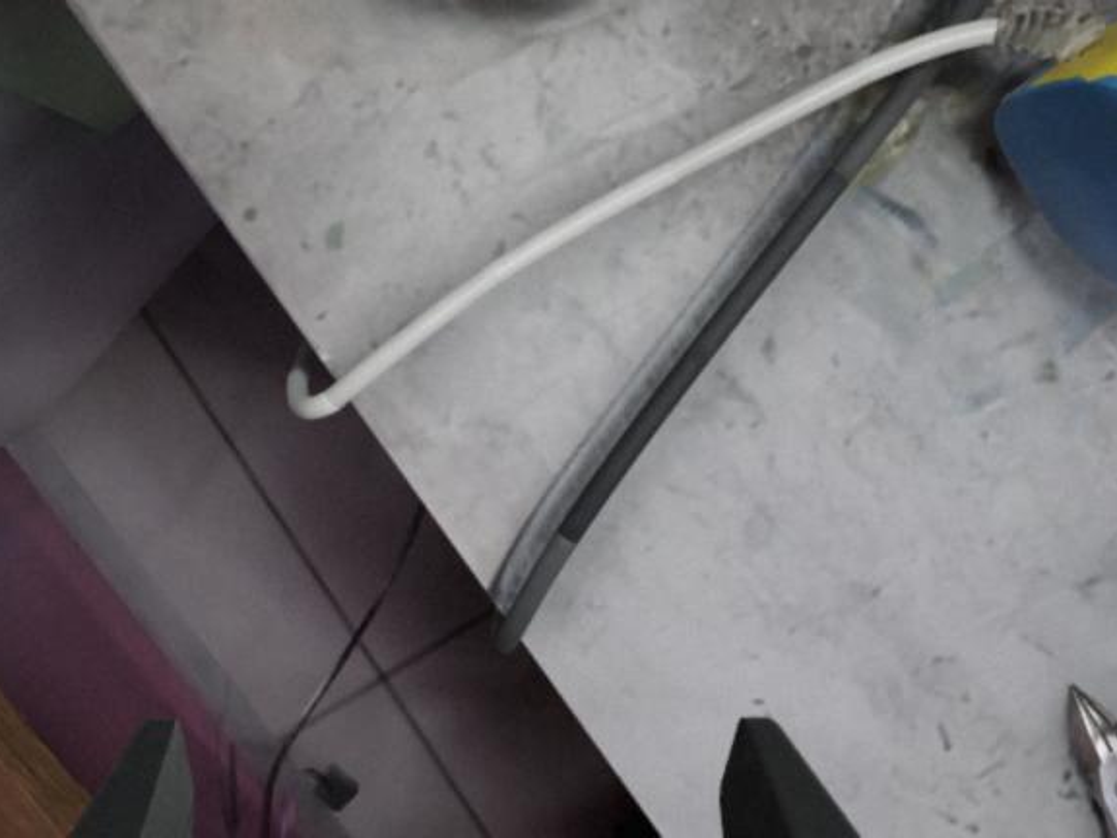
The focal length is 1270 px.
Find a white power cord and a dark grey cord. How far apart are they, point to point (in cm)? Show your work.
White power cord: pixel (722, 148), depth: about 19.2 cm
Dark grey cord: pixel (815, 204), depth: about 19.8 cm
Difference in the image plane: about 1.8 cm
Depth difference = 19.8 - 19.2 = 0.6 cm
Total distance = sqrt(difference in the image plane^2 + depth difference^2) = sqrt(1.8^2 + 0.6^2) = 1.9 cm
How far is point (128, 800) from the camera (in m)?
0.107
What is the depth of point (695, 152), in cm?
19.3
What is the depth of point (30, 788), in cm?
25.6
